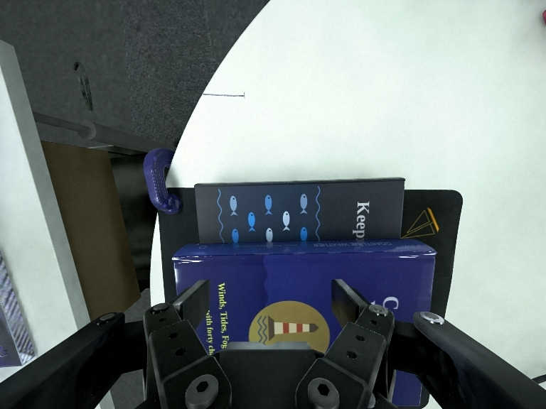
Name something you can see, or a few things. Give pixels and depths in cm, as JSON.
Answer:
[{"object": "dark book", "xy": [217, 216], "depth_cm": 20.6}]

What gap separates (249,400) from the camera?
4.4 cm

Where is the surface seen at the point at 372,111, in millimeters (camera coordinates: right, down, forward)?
(130, -123, 234)

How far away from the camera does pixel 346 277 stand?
0.579ft

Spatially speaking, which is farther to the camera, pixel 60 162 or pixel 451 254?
pixel 60 162

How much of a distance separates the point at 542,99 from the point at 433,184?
166 mm

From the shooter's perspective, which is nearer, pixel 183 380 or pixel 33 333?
pixel 183 380

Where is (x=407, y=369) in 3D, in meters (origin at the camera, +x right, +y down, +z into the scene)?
(0.054, 0.066, 0.071)

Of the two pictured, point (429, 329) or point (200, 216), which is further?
point (200, 216)

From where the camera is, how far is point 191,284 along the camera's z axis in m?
0.18

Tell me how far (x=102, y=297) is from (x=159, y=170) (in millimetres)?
448

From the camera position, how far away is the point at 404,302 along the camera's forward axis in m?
0.18

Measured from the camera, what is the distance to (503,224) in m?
0.25

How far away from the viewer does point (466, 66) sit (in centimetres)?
22.4

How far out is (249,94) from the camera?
9.18 inches

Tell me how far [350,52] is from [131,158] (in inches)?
37.01

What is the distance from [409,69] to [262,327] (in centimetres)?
35.6

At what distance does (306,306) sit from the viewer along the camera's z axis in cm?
18.2
